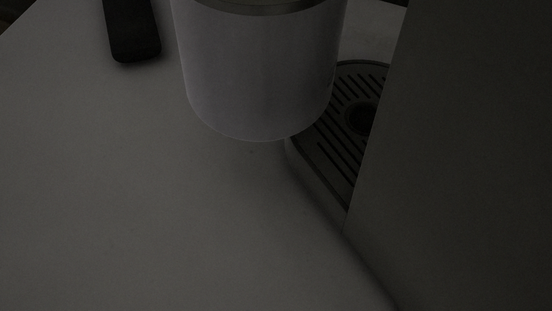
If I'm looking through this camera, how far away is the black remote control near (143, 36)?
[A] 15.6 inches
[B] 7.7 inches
A
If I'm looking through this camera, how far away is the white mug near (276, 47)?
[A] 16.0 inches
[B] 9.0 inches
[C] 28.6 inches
B
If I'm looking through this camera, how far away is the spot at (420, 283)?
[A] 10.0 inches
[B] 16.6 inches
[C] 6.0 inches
A
